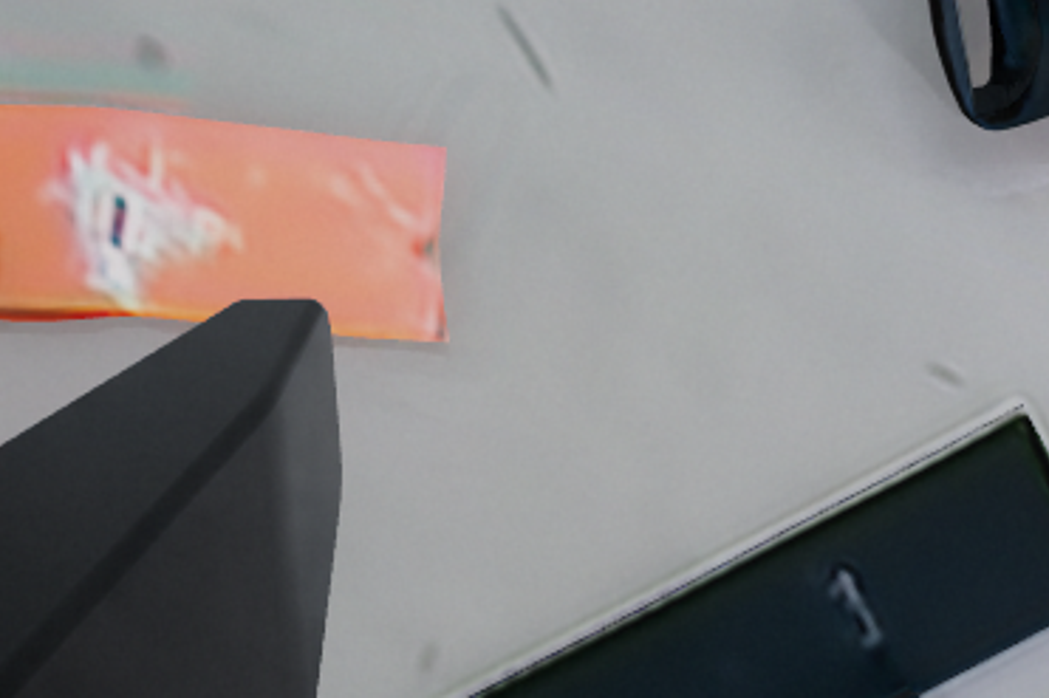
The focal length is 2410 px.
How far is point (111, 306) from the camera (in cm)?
23.5
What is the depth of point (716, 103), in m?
0.237
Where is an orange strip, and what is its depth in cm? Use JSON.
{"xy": [52, 219], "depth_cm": 23.5}
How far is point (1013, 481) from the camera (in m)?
0.239
